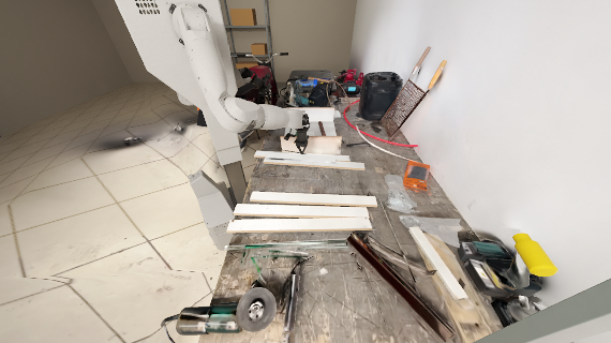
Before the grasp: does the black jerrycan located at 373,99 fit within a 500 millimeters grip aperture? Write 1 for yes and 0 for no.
1

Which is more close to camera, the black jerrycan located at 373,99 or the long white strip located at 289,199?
the long white strip

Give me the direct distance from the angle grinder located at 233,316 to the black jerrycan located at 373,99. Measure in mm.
1671 millimeters

